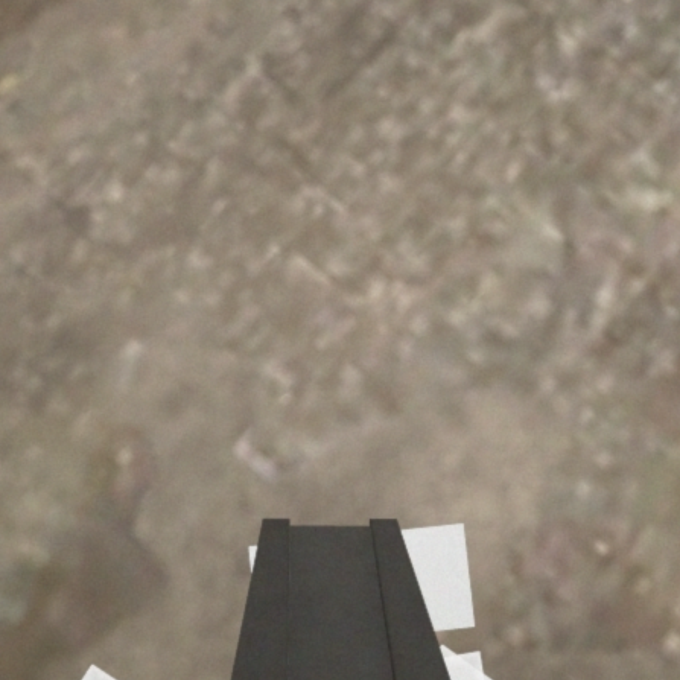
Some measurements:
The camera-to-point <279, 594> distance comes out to 95 mm.
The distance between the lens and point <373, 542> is 107 mm.
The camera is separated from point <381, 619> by 93 mm.
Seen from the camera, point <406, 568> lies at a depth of 101 mm.
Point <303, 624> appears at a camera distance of 91 mm.
